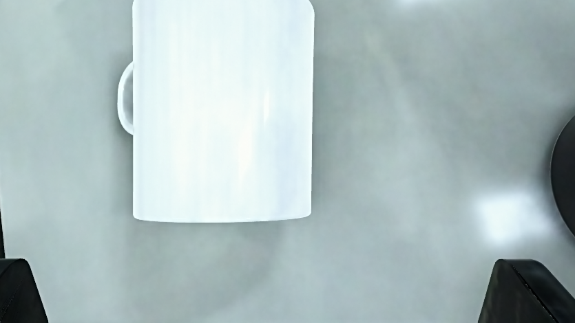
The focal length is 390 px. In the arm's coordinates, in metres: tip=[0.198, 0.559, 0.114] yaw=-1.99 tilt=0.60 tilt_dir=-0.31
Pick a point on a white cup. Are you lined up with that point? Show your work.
White cup: at (196, 92)
Spot straight below the gripper: (280, 227)
Gap right in the image: about -0.023 m
Gap up in the image: about 0.044 m
Image right, in the arm's axes = (cos(yaw), sin(yaw)) = (cos(-1.99), sin(-1.99)) = (-0.407, -0.913)
Image up, in the arm's axes = (-sin(yaw), cos(yaw)) = (0.913, -0.407)
Move = gap right * image right + gap up * image up = -0.023 * (-0.407, -0.913) + 0.044 * (0.913, -0.407) = (0.050, 0.003) m
Goal = tip + move = (0.198, 0.559) + (0.050, 0.003) = (0.248, 0.562) m
Length of the move = sqrt(0.050^2 + 0.003^2) = 0.050 m
Lined up (within 0.02 m)? 0.050 >= 0.02, so no
